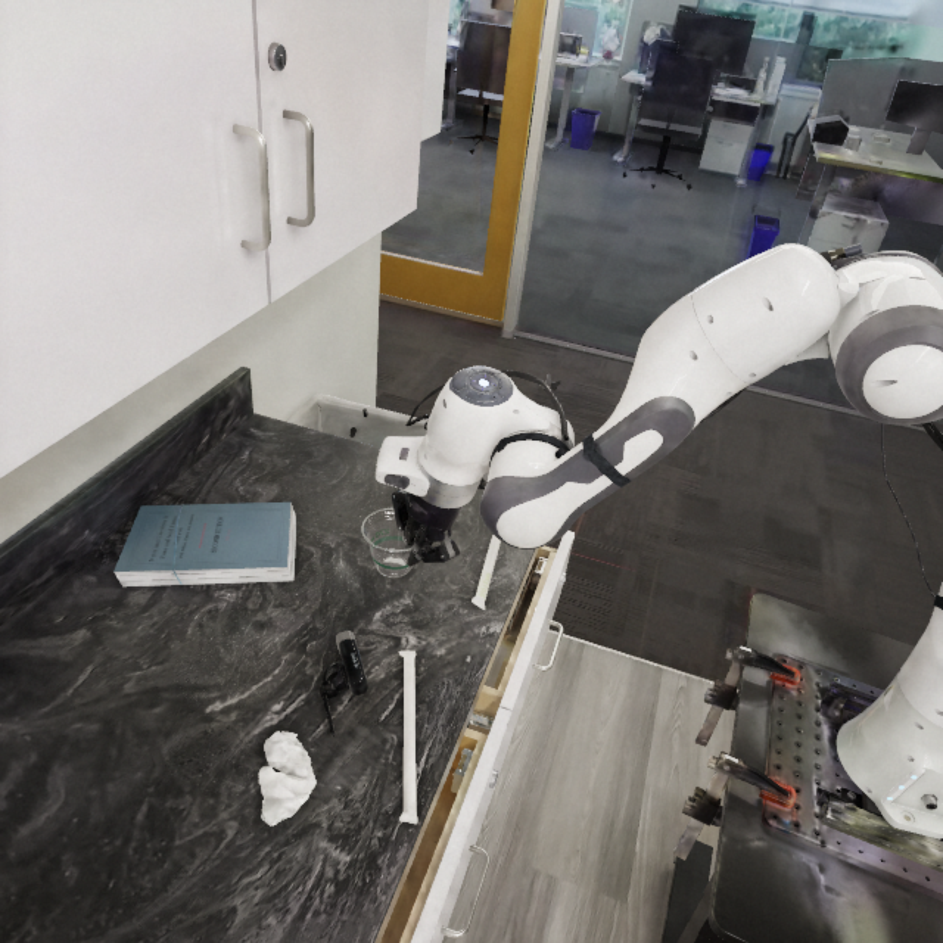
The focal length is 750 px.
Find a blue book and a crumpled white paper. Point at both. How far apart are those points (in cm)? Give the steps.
Blue book: at (230, 529), depth ≈ 113.3 cm
Crumpled white paper: at (283, 753), depth ≈ 82.4 cm
Difference in the image plane ≈ 27.1 cm
Depth difference = 113.3 − 82.4 = 30.9 cm
Distance = √(difference in the image plane² + depth difference²) = √(27.1² + 30.9²) = 41.1 cm
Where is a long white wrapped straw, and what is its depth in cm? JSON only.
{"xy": [408, 755], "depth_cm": 87.1}
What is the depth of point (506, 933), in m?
1.54
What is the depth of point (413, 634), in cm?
103.7
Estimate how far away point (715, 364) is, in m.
0.71
